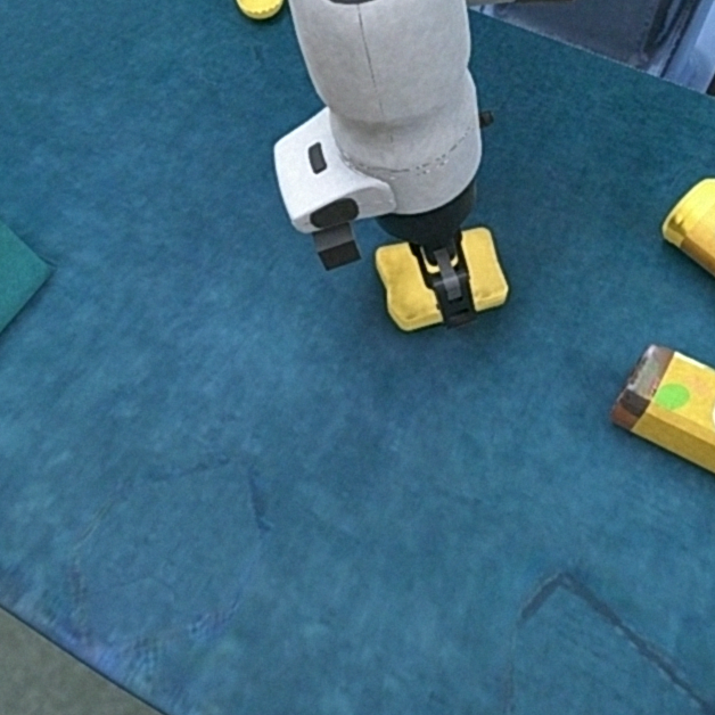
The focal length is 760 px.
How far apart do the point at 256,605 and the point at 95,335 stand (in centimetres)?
27.8

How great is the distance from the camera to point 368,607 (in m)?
0.56

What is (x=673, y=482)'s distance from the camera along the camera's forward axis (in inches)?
22.99

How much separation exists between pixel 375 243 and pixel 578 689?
39.9 cm

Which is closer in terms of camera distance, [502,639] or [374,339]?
[502,639]

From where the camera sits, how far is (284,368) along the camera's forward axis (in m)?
0.65

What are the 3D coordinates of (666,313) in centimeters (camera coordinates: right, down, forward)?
(26.0, -3.7, 64.4)

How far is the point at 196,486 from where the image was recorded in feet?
1.99

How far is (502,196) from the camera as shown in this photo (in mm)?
705

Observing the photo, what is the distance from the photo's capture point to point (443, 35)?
37.2 cm

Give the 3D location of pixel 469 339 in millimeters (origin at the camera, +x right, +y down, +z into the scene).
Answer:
(95, -15, 646)

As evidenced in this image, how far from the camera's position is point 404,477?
60.0 centimetres

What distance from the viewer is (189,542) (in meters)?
0.59

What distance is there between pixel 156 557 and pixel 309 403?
170 millimetres

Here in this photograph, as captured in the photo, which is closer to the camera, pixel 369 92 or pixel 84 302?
pixel 369 92

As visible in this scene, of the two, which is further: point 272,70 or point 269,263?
point 272,70

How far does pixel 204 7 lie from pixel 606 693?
0.76 m
